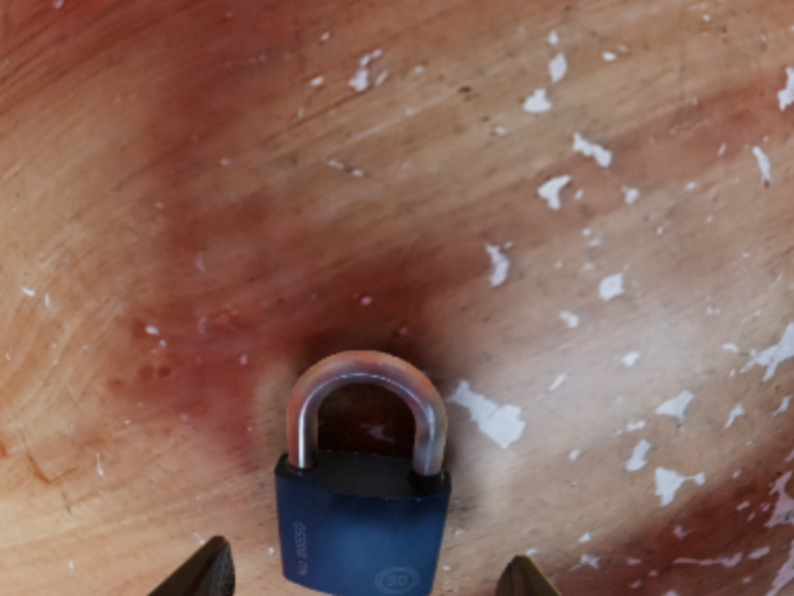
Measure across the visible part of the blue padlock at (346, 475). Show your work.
Real span ≈ 3.7 cm
Edges: (274, 475), (451, 475)
Span in the image = 451 - 274 = 177 px
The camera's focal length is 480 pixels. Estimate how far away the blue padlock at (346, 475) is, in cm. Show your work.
Distance = focal length × real span / span in the image = 480 × 3.7 / 177 = 10.0 cm
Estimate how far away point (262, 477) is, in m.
0.109
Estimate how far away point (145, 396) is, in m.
0.105
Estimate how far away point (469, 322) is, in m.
0.094
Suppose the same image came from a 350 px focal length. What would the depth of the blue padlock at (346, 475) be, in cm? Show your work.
Distance = focal length × real span / span in the image = 350 × 3.7 / 177 = 7.3 cm
